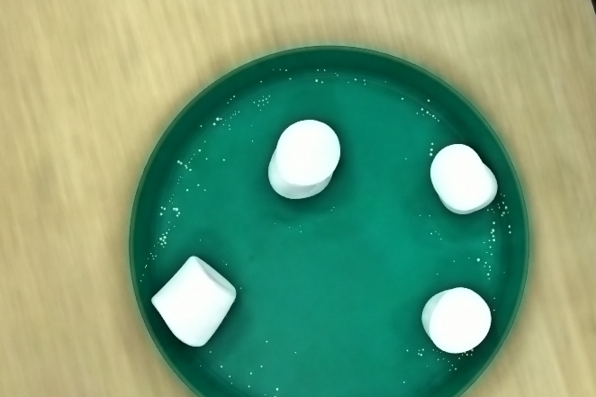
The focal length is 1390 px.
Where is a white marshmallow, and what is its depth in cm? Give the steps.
Position in the image: (205, 306)
Opposite edges: (170, 279), (219, 325)
Size in the image = √((219 - 170)² + (325 - 279)²) = 67 px
Physical size ≈ 3.1 cm
Depth = focal length · physical size / size in the image = 1390 · 3.1 / 67 = 64.3 cm
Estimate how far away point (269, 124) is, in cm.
66.1
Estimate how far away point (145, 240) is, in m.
0.647
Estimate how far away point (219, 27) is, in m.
0.668
